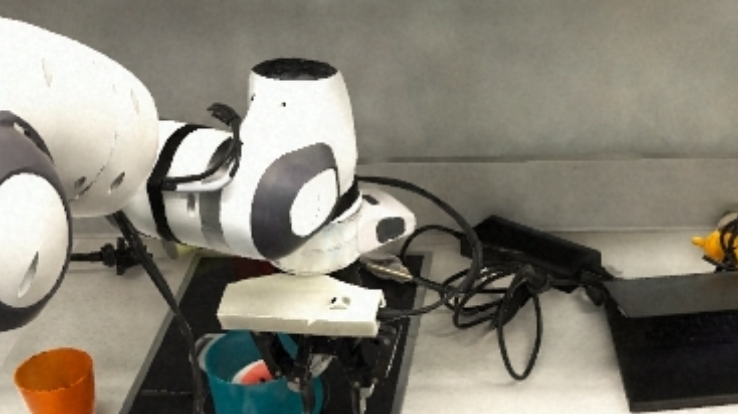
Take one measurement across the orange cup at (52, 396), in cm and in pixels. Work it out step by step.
Real size ≈ 6.9 cm
Endpoints: (22, 396), (94, 396)
Size in the image = 94 - 22 = 72 px
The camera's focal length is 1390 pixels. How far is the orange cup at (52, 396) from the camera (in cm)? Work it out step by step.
Distance = focal length · real size / size in the image = 1390 · 6.9 / 72 = 133.2 cm
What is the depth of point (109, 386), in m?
1.52
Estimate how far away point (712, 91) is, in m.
1.67
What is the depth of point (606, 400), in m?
1.46
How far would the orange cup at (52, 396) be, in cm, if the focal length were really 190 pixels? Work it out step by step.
Distance = focal length · real size / size in the image = 190 · 6.9 / 72 = 18.2 cm
